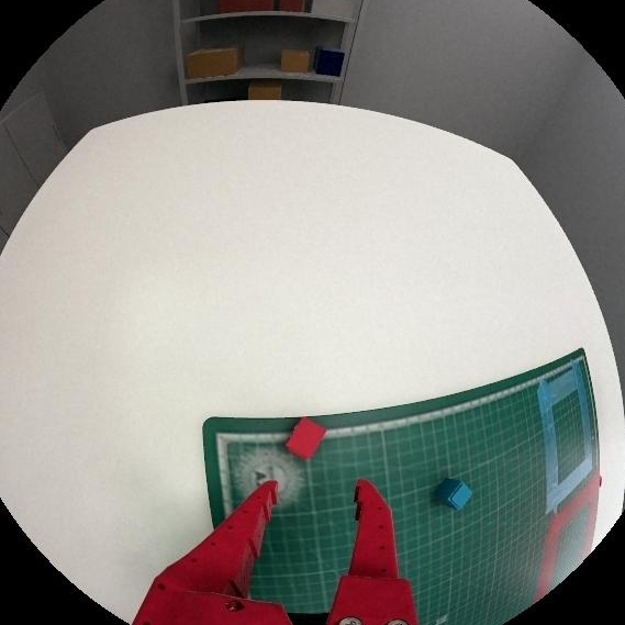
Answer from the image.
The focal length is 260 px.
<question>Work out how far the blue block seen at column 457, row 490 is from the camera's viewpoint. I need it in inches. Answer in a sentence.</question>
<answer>The distance between the lens and the blue block seen at column 457, row 490 is 4.6 inches.</answer>
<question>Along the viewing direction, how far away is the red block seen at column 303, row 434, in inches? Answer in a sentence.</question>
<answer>The camera is separated from the red block seen at column 303, row 434 by 5.1 inches.</answer>
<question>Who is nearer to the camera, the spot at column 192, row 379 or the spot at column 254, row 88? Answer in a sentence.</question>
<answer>Between the spot at column 192, row 379 and the spot at column 254, row 88, the one closer to the camera is the spot at column 192, row 379.</answer>
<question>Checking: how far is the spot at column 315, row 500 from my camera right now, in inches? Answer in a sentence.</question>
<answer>Along the camera's viewing axis, the spot at column 315, row 500 is 5.1 inches out.</answer>
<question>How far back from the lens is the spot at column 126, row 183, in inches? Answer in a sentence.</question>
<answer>From the viewpoint of this photo, the spot at column 126, row 183 is 8.8 inches away.</answer>
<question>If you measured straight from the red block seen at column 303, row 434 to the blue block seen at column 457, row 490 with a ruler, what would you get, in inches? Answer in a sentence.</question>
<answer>In the real scene, the red block seen at column 303, row 434 and the blue block seen at column 457, row 490 are separated by 4.3 inches, point to point.</answer>
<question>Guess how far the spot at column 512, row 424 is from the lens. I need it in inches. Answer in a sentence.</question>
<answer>The camera sees the spot at column 512, row 424 at a depth of 6.3 inches.</answer>
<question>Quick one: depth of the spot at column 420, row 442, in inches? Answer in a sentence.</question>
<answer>Looking through the camera, the spot at column 420, row 442 is about 5.9 inches away.</answer>
